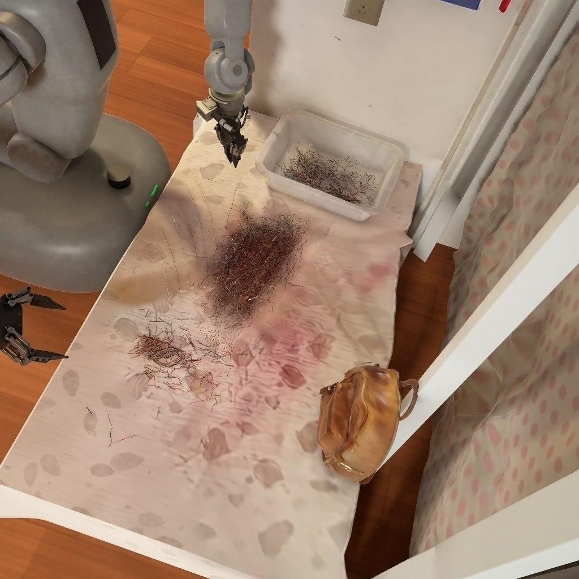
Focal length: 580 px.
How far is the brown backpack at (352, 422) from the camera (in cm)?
117.5
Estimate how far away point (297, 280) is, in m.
1.42
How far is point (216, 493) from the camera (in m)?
1.13
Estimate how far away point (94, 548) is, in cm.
131.8
